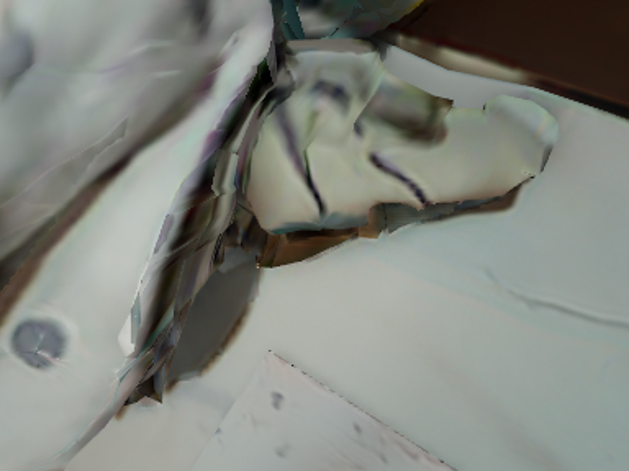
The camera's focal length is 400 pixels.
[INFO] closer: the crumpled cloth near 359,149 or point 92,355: Point 92,355.
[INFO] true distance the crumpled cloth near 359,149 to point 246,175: 3.9 centimeters.
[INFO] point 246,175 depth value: 13.7 centimeters.
